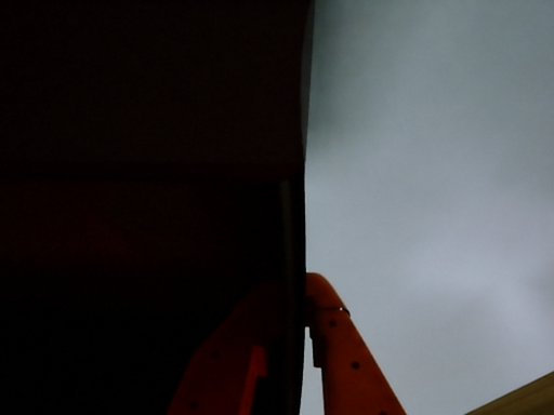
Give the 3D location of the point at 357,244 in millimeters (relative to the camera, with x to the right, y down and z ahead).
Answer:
(34, 16, 181)

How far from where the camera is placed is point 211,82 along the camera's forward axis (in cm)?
5.7

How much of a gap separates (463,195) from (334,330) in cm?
10.1

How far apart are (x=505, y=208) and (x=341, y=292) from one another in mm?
81

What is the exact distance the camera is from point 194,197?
118 mm

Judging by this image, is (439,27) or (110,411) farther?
(110,411)

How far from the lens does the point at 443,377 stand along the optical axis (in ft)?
0.93

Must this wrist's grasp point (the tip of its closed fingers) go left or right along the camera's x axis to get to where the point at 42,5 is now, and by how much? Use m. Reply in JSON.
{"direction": "left", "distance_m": 0.032}

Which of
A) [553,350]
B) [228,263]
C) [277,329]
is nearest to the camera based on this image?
[277,329]

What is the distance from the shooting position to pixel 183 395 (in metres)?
0.08

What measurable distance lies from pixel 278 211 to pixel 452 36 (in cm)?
6.9

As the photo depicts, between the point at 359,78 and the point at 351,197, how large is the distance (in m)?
0.05

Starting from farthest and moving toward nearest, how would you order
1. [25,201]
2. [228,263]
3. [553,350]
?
[553,350] → [228,263] → [25,201]

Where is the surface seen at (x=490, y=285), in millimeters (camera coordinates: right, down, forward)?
(105, 38, 208)

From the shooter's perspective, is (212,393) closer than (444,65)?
Yes

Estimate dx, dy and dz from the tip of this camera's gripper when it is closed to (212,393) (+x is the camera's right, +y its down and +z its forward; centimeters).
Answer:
(-0.4, 1.7, -2.8)

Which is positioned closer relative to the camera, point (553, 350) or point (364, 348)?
point (364, 348)

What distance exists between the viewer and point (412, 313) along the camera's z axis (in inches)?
8.78

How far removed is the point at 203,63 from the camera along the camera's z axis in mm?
60

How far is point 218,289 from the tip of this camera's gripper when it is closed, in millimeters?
48

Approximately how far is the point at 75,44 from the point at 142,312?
118 millimetres

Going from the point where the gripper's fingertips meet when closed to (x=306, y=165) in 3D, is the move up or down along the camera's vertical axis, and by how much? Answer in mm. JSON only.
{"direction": "up", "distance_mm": 32}

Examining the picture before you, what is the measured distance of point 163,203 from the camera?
0.12 meters

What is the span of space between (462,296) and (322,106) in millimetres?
137

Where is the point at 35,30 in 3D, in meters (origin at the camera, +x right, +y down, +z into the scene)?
(-0.038, -0.028, 0.066)

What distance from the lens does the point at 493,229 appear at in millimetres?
178

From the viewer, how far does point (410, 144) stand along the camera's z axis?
144 millimetres
